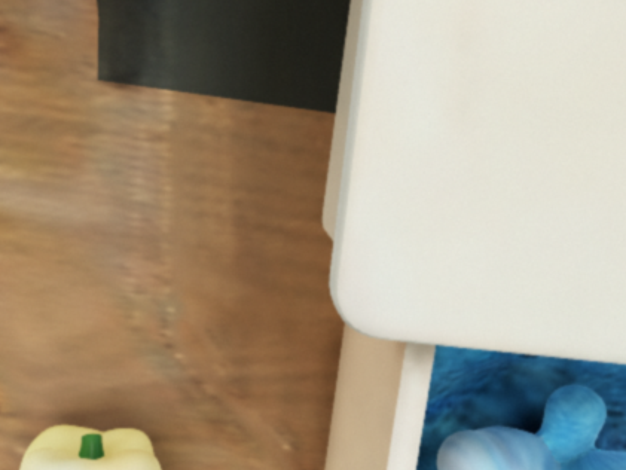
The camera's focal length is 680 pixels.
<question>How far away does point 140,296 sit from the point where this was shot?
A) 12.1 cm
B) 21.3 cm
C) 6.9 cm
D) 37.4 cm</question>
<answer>B</answer>
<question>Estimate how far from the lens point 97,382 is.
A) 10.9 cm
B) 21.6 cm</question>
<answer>B</answer>
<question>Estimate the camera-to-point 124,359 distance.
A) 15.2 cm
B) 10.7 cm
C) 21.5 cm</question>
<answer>C</answer>
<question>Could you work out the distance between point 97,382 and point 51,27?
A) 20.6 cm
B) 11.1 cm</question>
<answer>B</answer>
